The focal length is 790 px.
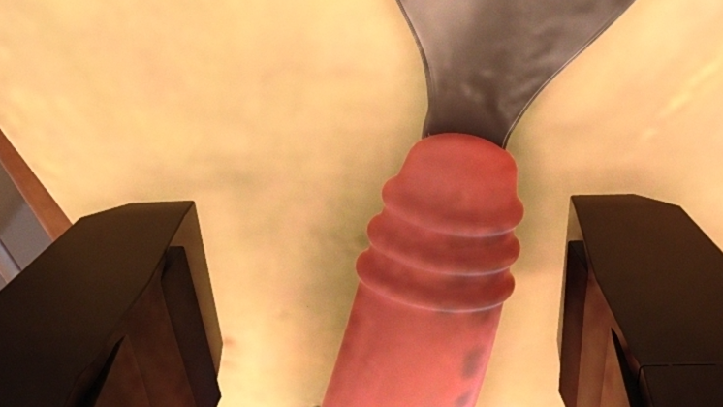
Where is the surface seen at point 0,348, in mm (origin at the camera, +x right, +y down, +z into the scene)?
(-30, 12, 67)

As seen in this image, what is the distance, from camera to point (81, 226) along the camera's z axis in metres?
0.084

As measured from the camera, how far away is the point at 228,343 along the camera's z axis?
0.122 meters

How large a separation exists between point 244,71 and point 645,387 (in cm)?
5.7

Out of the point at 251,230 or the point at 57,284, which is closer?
the point at 57,284

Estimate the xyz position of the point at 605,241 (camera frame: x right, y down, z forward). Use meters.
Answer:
(0.024, 0.004, 0.077)

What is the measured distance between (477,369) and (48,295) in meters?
0.053

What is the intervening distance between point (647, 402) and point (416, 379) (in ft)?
0.144

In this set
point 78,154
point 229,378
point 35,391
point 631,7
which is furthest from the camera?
point 229,378

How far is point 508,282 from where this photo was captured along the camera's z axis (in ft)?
0.311

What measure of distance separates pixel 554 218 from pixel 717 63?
0.090 feet

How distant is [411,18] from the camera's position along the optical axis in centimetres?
8.2

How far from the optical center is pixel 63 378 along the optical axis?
0.205 feet

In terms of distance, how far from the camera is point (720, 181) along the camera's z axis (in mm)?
94

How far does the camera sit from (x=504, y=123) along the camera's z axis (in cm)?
8.7

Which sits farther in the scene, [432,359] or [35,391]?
[432,359]

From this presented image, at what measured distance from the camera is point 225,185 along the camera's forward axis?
103 millimetres
